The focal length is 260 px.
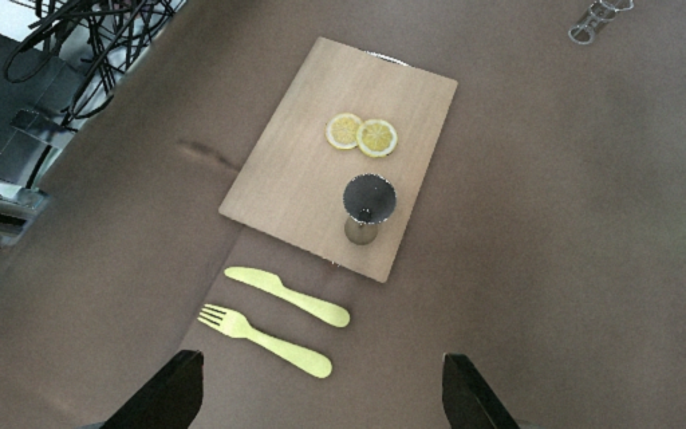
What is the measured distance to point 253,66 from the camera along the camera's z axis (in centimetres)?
43.2

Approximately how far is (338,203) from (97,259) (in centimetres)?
32.5

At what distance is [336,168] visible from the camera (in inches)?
14.36

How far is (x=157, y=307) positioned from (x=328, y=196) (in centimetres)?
25.6

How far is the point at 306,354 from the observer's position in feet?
0.999

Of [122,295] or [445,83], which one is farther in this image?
[445,83]

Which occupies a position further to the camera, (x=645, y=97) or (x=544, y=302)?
(x=645, y=97)

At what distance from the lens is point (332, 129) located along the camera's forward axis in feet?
1.241

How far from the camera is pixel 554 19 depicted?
0.460m

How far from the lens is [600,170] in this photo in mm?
377

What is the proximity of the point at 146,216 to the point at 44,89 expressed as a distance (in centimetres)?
24.8

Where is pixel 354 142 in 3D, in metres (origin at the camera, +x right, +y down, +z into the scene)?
(0.016, -0.102, 0.372)

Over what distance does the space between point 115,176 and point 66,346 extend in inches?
8.77

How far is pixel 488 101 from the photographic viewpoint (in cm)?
41.2

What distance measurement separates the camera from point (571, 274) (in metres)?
0.336

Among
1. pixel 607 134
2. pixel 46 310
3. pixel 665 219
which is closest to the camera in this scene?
pixel 46 310

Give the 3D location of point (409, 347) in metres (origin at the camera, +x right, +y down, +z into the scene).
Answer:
(0.079, 0.160, 0.312)
